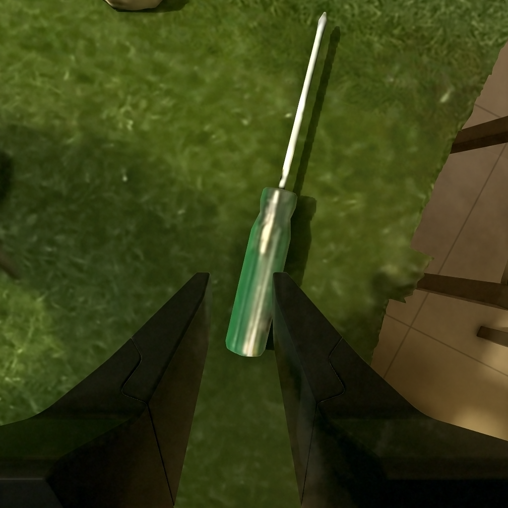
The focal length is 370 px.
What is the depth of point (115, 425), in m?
0.052
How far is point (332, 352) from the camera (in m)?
0.072
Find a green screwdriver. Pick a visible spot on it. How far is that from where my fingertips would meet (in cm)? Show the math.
Where the fingertips would meet: pixel (242, 286), depth ≈ 11.1 cm
Green screwdriver: pixel (244, 335), depth ≈ 19.0 cm
Forward = object depth − fingertip depth = 19.0 − 11.1 = 7.9 cm
Right of the fingertips ≈ -0.1 cm
Down from the fingertips ≈ 3.3 cm
Distance = √(forward² + right² + down²) = √(7.9² + (-0.1)² + 3.3²) = 8.6 cm
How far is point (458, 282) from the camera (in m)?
0.556
